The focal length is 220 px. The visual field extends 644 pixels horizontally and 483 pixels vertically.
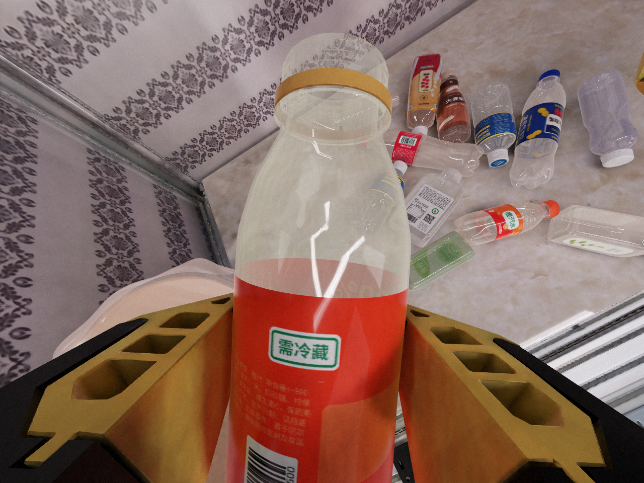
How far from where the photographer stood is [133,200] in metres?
0.464

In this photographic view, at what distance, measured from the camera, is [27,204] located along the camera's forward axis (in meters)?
0.293

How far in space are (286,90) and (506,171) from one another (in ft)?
1.781

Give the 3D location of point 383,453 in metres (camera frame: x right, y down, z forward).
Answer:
(0.018, 0.062, 0.065)

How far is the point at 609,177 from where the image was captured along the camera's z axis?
0.395 metres

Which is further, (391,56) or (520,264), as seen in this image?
(391,56)

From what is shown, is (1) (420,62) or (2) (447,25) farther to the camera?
(2) (447,25)

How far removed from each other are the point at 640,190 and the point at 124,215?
92.2 centimetres

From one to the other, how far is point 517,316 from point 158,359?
1.640 ft

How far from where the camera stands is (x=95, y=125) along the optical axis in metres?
0.429

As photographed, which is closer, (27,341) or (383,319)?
(383,319)

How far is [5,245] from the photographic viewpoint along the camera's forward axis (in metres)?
0.253

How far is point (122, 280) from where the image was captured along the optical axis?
0.352 metres

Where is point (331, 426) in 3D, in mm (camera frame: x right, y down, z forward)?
(2, 46, 56)

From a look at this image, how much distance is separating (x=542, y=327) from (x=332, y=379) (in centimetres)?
48.3

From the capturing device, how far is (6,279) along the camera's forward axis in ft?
0.783

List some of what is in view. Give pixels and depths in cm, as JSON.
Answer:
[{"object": "clear plastic bottle", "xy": [585, 226], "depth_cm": 33.8}, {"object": "plastic drink bottle", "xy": [421, 110], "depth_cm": 46.5}, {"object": "plastic soda bottle", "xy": [537, 128], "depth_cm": 39.5}]

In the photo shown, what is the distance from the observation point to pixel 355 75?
0.059m
